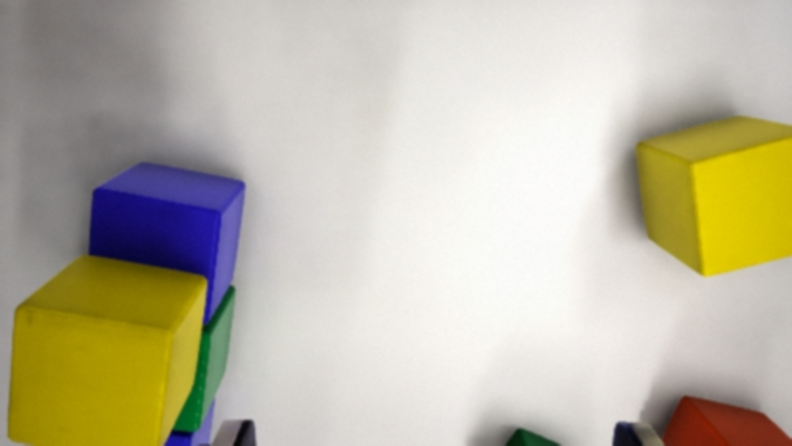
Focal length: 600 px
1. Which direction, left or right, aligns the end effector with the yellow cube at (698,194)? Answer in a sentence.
In this image, the yellow cube at (698,194) sits on the gripper's right.
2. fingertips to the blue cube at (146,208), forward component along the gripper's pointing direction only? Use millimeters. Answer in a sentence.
The gripper's remaining advance to be level with the blue cube at (146,208) is 84mm.
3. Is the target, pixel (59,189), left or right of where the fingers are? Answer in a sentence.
Relative to the gripper, pixel (59,189) is on the left.
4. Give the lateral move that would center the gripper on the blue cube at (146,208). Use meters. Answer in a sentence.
In the left-right direction, the blue cube at (146,208) is displaced from the claw by 0.103m to the left.
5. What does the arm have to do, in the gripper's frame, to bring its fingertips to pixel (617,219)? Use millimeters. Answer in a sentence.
The TCP reaches pixel (617,219) after a tool-frame translation of 97mm to the right, 12mm up and 141mm forward.
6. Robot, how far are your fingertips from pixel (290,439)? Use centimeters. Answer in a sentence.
From the end effector fingertips to pixel (290,439) it is 18.7cm.
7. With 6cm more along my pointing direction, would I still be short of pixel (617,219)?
Yes.
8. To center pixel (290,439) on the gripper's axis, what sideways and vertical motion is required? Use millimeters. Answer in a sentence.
To line the gripper up with pixel (290,439) in its own frame, it should move 65mm to the left and 108mm down.
